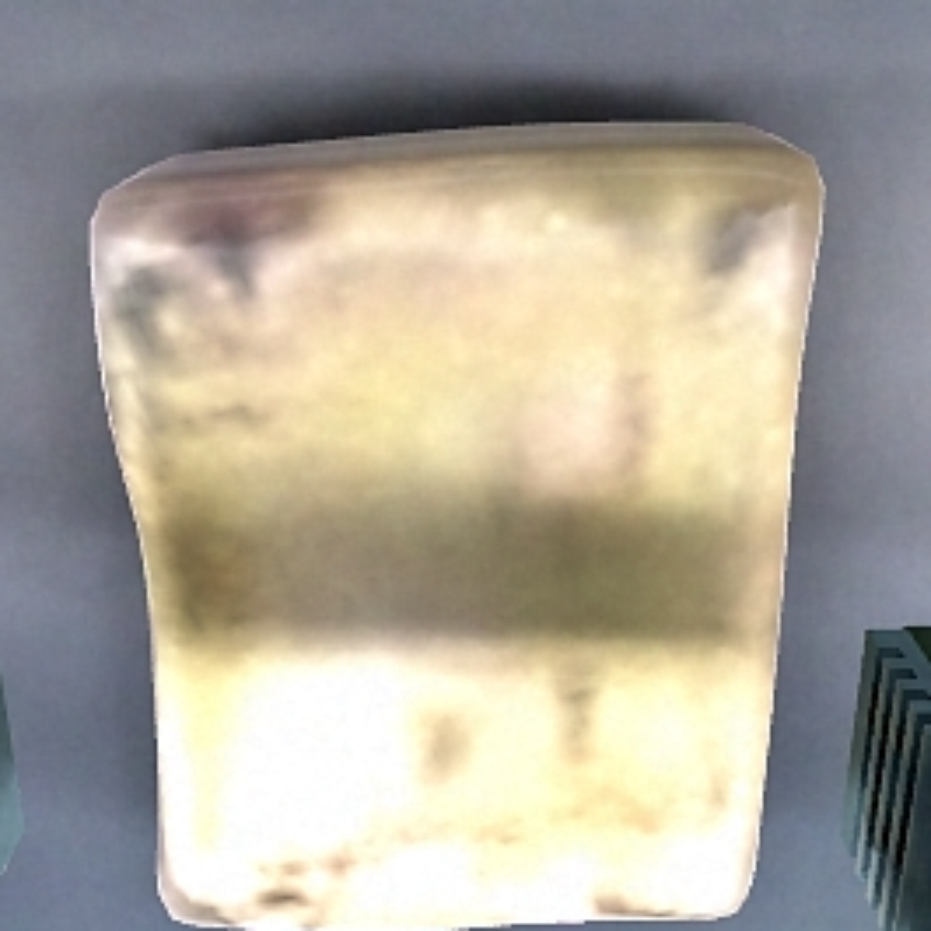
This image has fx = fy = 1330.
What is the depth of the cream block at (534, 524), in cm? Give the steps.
Actual size ≈ 7.1 cm
Edges: (140, 540), (787, 514)
Apparent size = √((787 - 140)² + (540 - 514)²) = 648 px
Depth = focal length × actual size / apparent size = 1330 × 7.1 / 648 = 14.6 cm
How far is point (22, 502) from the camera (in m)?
0.171
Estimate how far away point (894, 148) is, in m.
0.154
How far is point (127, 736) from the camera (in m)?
0.185
